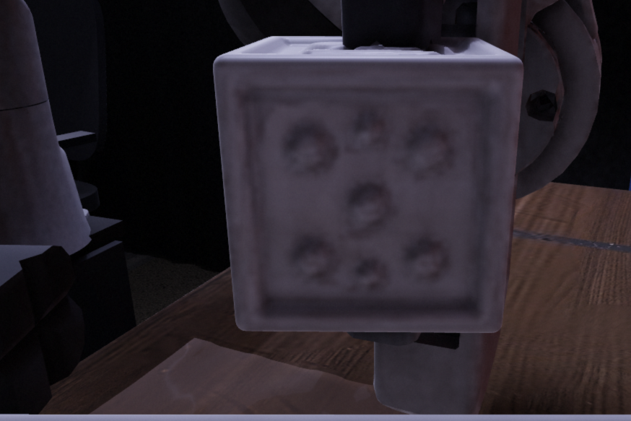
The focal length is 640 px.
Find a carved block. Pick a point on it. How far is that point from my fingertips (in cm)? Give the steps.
Where the fingertips would meet: pixel (367, 289), depth ~ 8.7 cm
Carved block: pixel (407, 212), depth ~ 11.6 cm
Ahead = object depth - fingertip depth = 11.6 - 8.7 = 2.9 cm
Right of the fingertips ~ 0.7 cm
Down from the fingertips ~ -1.2 cm
Straight-line distance = sqrt(ahead**2 + right**2 + down**2) = sqrt(2.9**2 + 0.7**2 + (-1.2)**2) = 3.2 cm
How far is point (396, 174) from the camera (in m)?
0.113
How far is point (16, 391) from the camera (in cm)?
7.1
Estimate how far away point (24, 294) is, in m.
0.073
